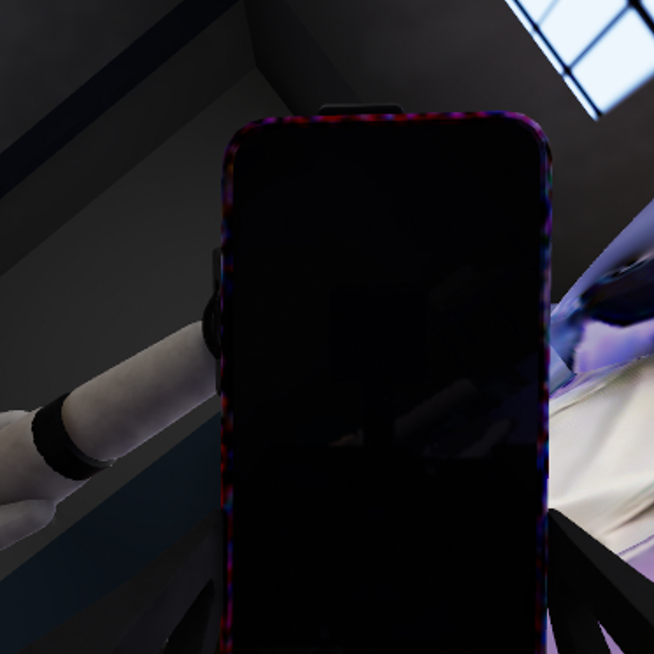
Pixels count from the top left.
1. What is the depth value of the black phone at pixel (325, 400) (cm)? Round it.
It's about 12 cm away.
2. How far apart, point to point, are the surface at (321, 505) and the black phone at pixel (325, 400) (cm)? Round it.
Around 2 cm, point to point.
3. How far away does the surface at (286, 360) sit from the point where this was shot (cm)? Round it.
It's about 12 cm away.
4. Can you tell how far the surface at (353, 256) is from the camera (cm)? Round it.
Depth: 12 cm.
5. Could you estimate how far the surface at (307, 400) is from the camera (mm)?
Depth: 120 mm.
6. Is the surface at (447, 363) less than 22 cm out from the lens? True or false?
True.
